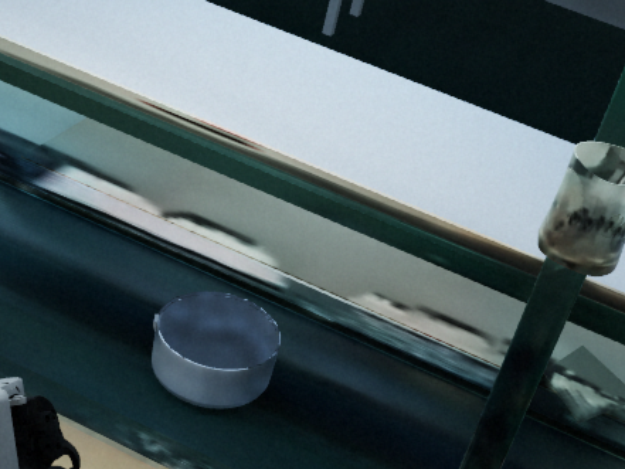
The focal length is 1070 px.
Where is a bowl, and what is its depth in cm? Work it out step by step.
Location: (216, 354)
Endpoints: (153, 349), (278, 349)
Size in pixels = 278 − 153 = 125 px
Physical size ≈ 17.3 cm
Depth = focal length × physical size / size in pixels = 1070 × 17.3 / 125 = 148.1 cm
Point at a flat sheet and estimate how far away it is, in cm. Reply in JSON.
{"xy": [566, 376], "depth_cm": 166.7}
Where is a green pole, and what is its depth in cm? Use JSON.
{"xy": [598, 228], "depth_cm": 90.1}
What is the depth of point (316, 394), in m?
1.512
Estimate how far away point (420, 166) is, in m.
1.180
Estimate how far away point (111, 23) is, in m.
1.301
